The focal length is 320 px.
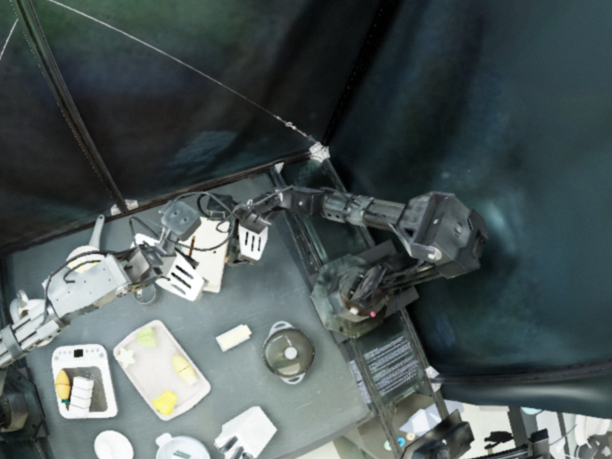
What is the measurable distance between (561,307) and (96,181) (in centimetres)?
95.1

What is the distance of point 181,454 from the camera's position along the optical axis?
0.577 m

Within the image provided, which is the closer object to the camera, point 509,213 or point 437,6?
point 437,6

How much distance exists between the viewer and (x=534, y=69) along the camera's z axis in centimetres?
34.8

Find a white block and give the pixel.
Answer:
(252, 428)

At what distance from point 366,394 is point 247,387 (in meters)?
0.304

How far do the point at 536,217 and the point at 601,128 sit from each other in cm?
19.4

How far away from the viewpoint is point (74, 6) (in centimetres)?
26.5

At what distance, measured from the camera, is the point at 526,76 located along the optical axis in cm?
36.4

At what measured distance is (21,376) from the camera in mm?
512

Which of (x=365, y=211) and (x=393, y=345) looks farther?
(x=393, y=345)

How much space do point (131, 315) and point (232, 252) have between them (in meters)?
0.317

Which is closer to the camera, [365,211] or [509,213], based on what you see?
[365,211]

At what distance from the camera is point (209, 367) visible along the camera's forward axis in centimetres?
69.7

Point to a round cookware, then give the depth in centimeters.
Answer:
[296, 348], 69.9 centimeters

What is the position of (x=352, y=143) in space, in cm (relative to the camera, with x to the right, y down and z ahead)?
(12.9, -22.7, 83.9)

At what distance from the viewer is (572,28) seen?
0.271m

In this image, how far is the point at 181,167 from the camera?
0.738m

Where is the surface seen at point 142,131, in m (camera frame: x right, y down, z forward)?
(-0.318, -0.192, 0.557)
